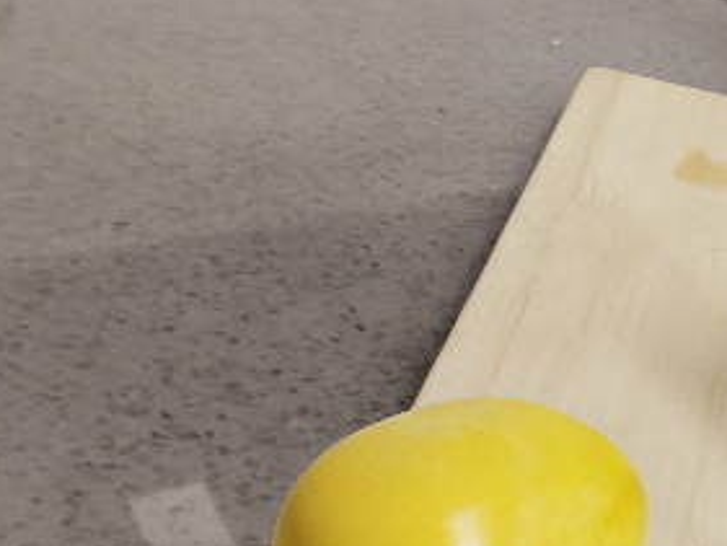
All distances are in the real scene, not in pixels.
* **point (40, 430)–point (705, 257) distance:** 0.216 meters.
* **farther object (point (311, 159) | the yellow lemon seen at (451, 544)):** Point (311, 159).
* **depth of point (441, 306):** 0.432 meters.
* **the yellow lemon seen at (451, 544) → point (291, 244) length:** 0.235 meters.
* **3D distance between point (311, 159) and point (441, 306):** 0.103 meters.
